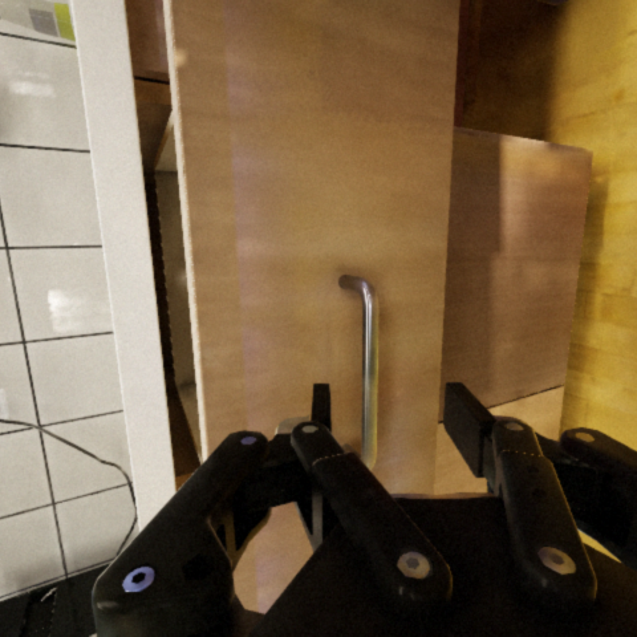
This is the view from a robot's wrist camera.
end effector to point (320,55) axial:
44mm.
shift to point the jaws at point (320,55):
29mm left / 155mm up.
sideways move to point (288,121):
44mm left.
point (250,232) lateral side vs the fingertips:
Left.
